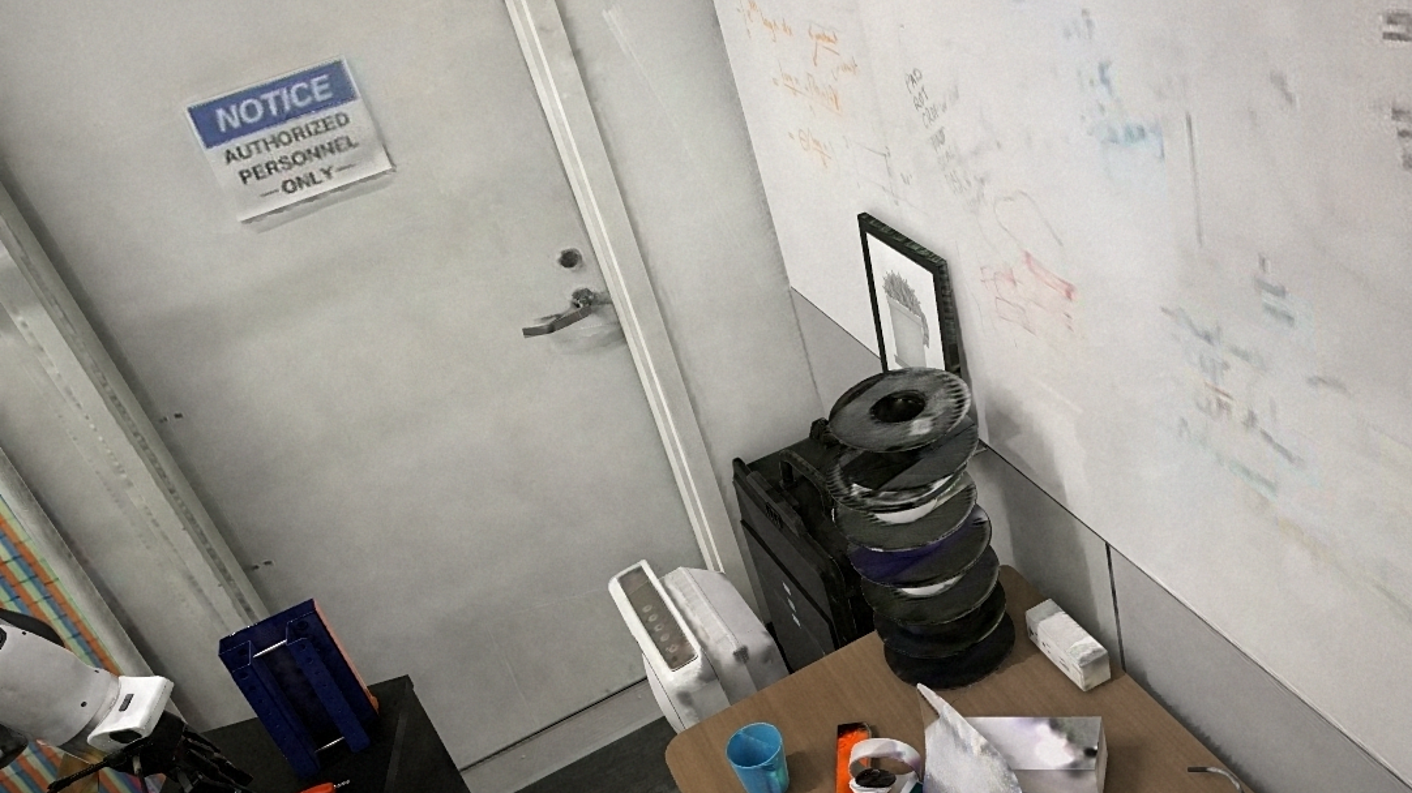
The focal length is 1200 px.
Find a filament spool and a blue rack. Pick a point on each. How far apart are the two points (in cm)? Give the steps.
Filament spool: at (920, 568), depth: about 167.2 cm
Blue rack: at (311, 697), depth: about 157.2 cm
Difference across the image: about 81.8 cm
Depth difference = 167.2 - 157.2 = 10.0 cm
Total distance = sqrt(difference across the image^2 + depth difference^2) = sqrt(81.8^2 + 10.0^2) = 82.4 cm
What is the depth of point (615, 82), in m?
2.220
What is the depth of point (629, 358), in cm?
259.3
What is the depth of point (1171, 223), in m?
1.211
